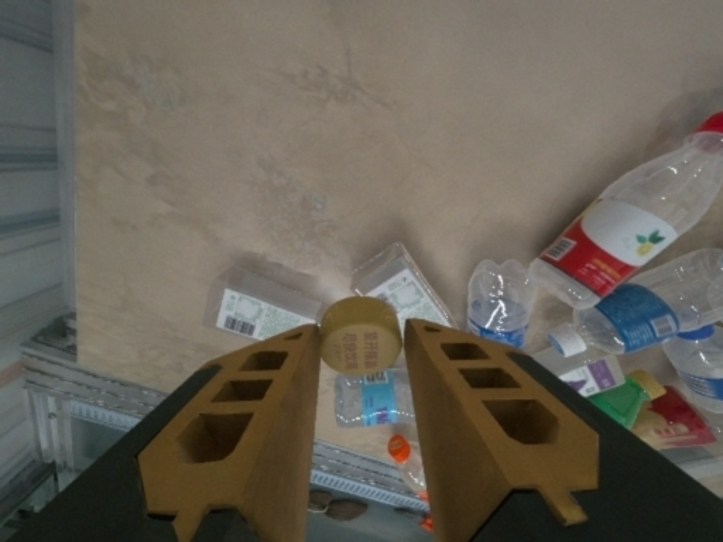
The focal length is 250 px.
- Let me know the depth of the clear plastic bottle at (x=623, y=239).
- Looks like 0.194 meters.
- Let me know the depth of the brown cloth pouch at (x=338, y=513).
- Looks like 0.477 meters.
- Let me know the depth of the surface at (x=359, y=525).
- Looks like 0.535 meters.
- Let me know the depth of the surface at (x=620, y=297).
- Looks like 0.240 meters.
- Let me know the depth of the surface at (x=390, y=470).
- Looks like 0.443 meters.
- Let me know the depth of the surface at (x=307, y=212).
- Looks like 0.245 meters.
